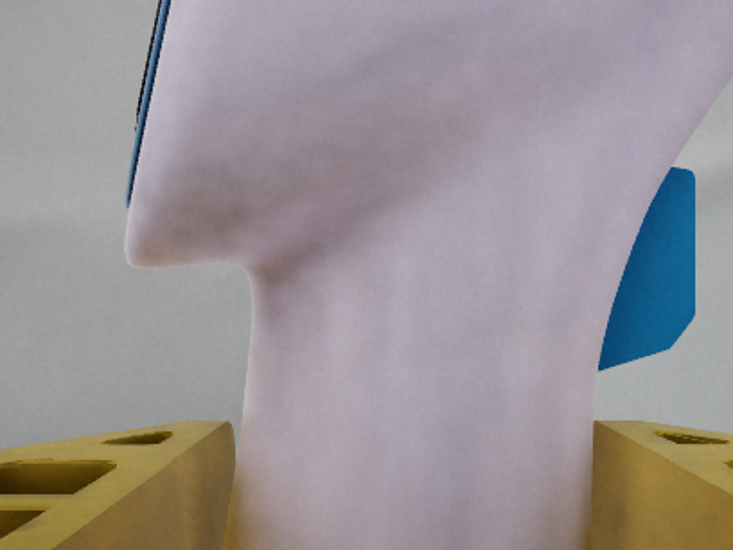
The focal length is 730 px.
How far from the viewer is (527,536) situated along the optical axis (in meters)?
0.068

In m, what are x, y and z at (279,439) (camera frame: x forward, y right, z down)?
(0.066, -0.008, 0.015)

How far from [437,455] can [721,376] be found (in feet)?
0.854

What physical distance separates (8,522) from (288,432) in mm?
23

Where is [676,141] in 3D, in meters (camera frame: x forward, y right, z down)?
(0.069, 0.030, -0.013)

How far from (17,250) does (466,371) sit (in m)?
0.180

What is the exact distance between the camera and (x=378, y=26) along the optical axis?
5.1 centimetres

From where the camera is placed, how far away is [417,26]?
0.052 m

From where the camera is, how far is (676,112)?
0.067 metres

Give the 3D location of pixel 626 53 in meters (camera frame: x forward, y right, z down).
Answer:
(0.061, 0.022, -0.019)

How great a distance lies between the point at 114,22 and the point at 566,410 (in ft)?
0.672

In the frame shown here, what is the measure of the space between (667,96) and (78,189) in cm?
18.7

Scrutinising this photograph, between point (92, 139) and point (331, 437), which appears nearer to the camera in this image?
point (331, 437)

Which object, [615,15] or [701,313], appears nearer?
[615,15]

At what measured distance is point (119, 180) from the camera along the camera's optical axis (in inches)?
8.63

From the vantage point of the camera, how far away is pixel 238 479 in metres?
0.073

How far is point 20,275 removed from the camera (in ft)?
0.679

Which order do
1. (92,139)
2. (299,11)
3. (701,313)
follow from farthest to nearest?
1. (701,313)
2. (92,139)
3. (299,11)

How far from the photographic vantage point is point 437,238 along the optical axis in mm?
61

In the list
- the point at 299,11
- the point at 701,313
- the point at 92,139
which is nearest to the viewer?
the point at 299,11

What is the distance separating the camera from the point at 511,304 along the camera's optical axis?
2.51 inches

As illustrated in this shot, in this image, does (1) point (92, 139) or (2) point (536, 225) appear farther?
(1) point (92, 139)

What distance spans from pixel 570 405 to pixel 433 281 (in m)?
0.019
